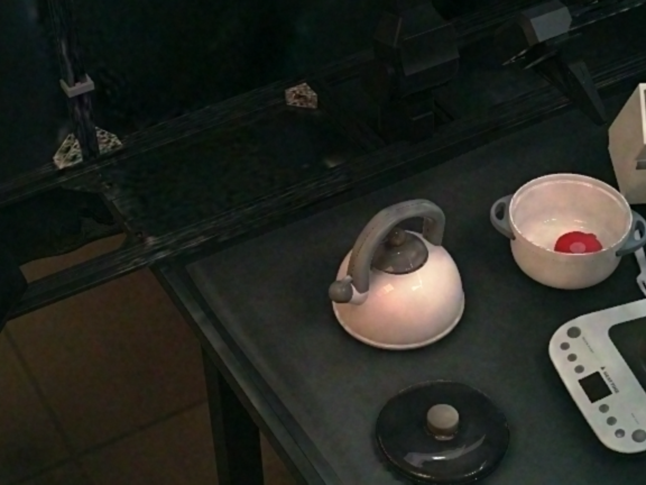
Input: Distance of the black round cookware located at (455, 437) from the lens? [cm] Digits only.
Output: 117
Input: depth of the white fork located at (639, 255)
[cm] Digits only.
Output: 134
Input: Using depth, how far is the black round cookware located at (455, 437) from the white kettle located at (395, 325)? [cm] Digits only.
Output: 13
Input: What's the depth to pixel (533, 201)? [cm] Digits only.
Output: 136
